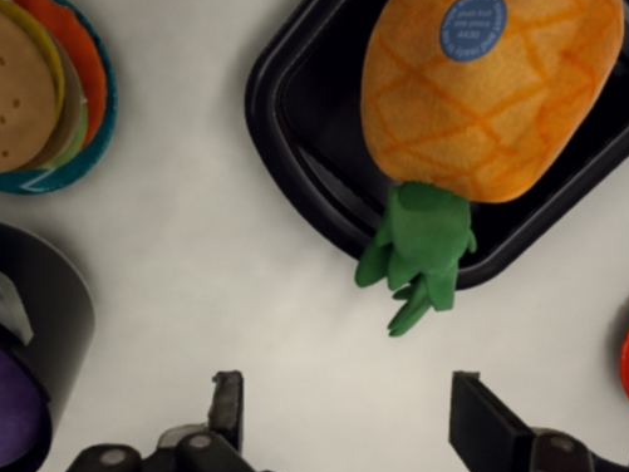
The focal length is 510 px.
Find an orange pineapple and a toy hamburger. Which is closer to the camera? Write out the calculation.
Orange pineapple: pixel (510, 15), depth ≈ 15.5 cm
Toy hamburger: pixel (29, 83), depth ≈ 18.7 cm
Depths: 15.5 < 18.7
Closer: orange pineapple
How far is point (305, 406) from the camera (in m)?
0.306
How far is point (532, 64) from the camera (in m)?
0.157
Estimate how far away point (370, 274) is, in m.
0.222
